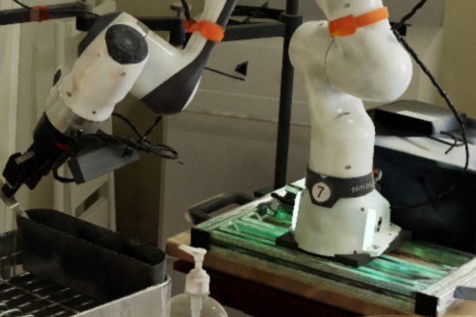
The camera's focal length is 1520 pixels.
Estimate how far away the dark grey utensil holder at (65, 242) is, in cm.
243.6
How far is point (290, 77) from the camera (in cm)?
299.2
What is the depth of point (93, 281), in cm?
234.3
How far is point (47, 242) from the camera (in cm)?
237.8
